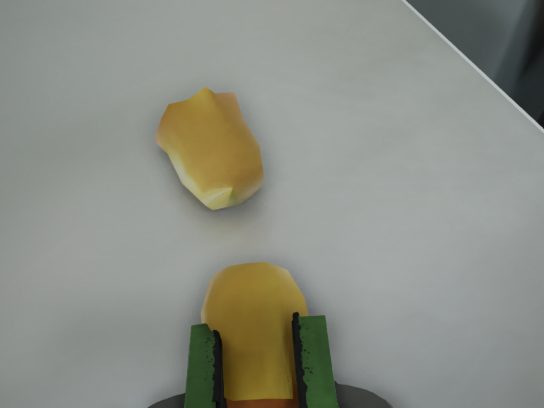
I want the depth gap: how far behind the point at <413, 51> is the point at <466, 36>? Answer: I'd say 11.8 in.
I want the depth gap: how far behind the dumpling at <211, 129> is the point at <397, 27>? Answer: I'd say 2.3 in.
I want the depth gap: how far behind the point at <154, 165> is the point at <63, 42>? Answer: I'd say 1.3 in.
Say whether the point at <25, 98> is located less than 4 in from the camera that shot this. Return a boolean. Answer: False
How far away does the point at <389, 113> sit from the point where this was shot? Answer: Somewhere near 8.6 in.
